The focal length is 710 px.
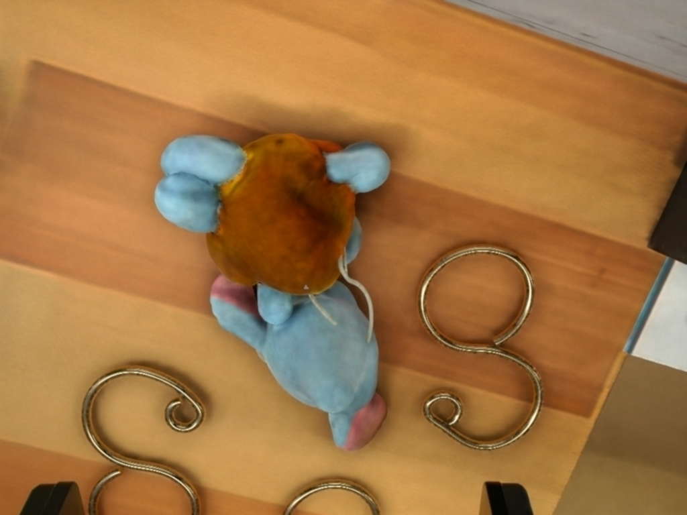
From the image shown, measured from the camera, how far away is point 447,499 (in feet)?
0.81

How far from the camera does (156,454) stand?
23.4 centimetres

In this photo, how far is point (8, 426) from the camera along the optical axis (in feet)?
0.75

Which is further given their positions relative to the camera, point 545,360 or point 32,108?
point 545,360

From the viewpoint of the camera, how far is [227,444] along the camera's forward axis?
0.770 ft

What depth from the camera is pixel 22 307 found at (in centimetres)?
21.7

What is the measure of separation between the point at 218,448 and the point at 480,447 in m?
0.09

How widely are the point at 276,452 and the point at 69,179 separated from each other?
4.32 inches

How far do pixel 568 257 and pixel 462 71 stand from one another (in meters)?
0.07

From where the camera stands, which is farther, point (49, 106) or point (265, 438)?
point (265, 438)

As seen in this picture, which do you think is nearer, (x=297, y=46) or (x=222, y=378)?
(x=297, y=46)

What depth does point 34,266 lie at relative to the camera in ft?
0.70

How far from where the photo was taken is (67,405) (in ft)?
0.74

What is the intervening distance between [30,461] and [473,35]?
0.19 metres

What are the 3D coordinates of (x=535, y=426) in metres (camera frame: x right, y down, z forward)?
(0.065, 0.057, 0.241)

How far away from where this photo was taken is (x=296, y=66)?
0.666 feet

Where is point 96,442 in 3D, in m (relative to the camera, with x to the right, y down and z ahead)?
(-0.079, 0.059, 0.227)
